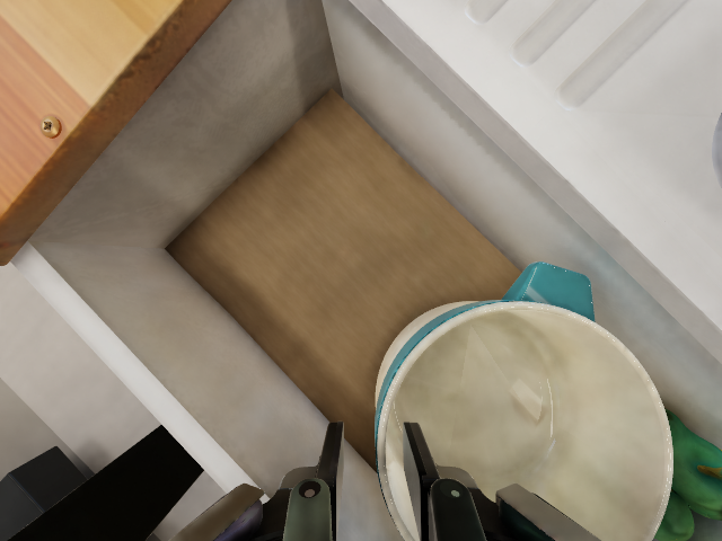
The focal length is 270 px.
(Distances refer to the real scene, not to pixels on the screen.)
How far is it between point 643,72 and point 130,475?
1.504 ft

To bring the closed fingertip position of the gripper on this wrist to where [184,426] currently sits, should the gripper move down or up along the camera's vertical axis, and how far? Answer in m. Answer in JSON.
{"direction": "up", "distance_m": 0.020}

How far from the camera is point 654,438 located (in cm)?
11.8

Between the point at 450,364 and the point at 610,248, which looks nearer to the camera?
the point at 610,248

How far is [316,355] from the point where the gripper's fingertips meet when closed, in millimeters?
66

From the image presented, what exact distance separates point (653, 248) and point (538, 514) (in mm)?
80

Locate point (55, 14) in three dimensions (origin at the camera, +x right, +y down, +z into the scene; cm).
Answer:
(-10.1, -8.5, 9.0)

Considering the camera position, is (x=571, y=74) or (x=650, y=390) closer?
(x=571, y=74)

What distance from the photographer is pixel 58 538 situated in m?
0.215

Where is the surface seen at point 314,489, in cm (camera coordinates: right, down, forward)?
(-1.4, 6.5, 8.0)

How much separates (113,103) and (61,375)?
1.026 m

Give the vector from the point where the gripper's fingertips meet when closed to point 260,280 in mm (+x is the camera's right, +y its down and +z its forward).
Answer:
(-72, -75, 53)

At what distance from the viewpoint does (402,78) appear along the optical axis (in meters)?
0.125

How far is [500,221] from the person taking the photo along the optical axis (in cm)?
15.8

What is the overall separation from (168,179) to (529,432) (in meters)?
0.252

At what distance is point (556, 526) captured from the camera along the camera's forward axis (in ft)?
0.220

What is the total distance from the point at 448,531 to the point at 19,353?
1.179 meters

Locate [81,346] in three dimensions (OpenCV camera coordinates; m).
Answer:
(-0.747, 0.204, 0.727)

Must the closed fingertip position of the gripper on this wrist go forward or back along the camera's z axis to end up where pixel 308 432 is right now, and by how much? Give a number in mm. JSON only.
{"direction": "forward", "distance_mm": 25}

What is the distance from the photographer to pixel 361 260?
181 millimetres

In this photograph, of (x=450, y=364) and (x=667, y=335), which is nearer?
(x=667, y=335)

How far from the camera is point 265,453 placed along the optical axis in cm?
11.8

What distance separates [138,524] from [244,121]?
1.204 feet

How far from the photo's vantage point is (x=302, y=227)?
0.589 feet

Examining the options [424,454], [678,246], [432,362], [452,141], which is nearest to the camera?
[678,246]

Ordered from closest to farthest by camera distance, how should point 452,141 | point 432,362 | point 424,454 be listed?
point 424,454 < point 452,141 < point 432,362

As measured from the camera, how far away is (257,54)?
123mm
